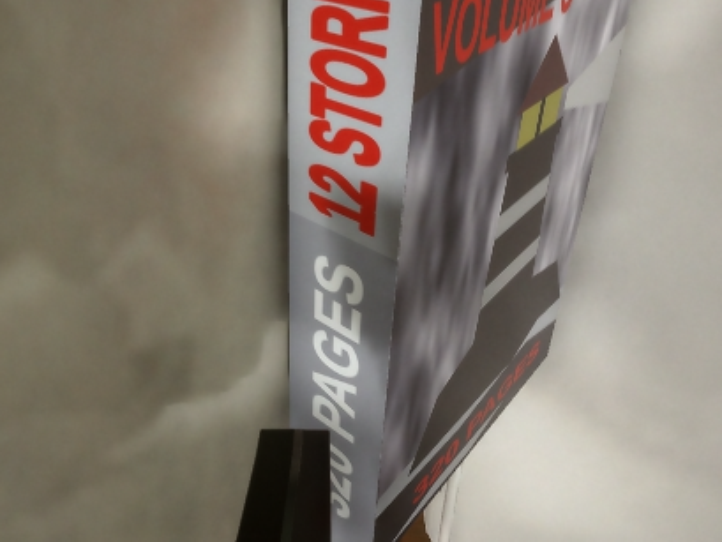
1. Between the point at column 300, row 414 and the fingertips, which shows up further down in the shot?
the fingertips
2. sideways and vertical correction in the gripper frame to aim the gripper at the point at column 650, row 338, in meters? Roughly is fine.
right 0.11 m and down 0.02 m
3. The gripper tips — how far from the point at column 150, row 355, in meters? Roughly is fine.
about 0.03 m
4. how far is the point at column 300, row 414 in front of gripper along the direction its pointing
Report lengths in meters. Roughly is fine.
about 0.05 m
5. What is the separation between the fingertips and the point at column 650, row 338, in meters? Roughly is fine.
about 0.16 m
